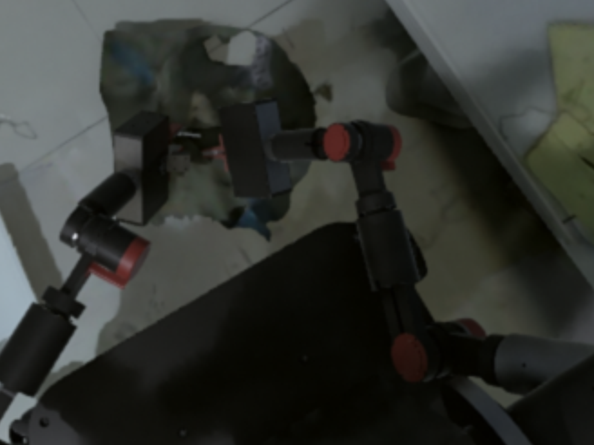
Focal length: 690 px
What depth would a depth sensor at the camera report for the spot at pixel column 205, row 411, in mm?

933

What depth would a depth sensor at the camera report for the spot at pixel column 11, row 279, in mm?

1210

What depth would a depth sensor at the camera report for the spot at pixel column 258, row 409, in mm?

940

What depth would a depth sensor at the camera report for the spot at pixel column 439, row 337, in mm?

856

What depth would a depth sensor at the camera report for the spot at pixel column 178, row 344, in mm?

936

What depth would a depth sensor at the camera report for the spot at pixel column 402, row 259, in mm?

853

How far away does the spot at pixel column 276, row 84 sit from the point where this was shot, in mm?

1236

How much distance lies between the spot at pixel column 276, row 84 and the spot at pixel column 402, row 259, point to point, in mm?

510

